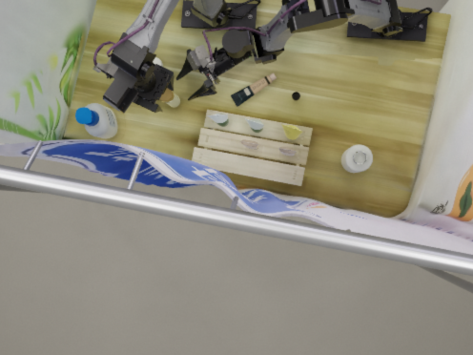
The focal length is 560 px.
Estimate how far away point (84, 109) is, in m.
1.44
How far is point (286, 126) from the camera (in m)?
1.38
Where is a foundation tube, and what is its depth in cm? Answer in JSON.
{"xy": [236, 96], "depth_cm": 156.5}
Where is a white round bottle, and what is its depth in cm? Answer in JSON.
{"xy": [350, 160], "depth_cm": 141.2}
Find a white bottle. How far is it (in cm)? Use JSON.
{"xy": [101, 118], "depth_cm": 149.7}
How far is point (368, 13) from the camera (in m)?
1.29
